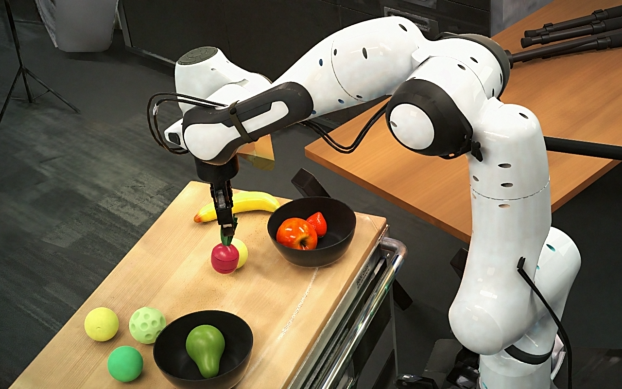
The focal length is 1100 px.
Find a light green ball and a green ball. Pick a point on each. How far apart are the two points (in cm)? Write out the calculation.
Light green ball: at (140, 320), depth: about 191.5 cm
Green ball: at (124, 368), depth: about 184.3 cm
Difference in the image plane: about 7.4 cm
Depth difference = 191.5 - 184.3 = 7.2 cm
Total distance = sqrt(difference in the image plane^2 + depth difference^2) = sqrt(7.4^2 + 7.2^2) = 10.3 cm
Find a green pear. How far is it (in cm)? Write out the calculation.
Pixel: (201, 340)
Opposite edges: (194, 328), (219, 365)
Span in pixels = sqrt((219 - 194)^2 + (365 - 328)^2) = 45 px
Actual span: about 7.6 cm
Depth = focal length * actual span / span in pixels = 1100 * 7.6 / 45 = 185.8 cm
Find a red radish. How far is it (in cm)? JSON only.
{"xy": [229, 250], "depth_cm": 198.7}
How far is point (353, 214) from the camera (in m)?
2.102
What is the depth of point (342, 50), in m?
1.532
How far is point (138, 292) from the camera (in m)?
2.072
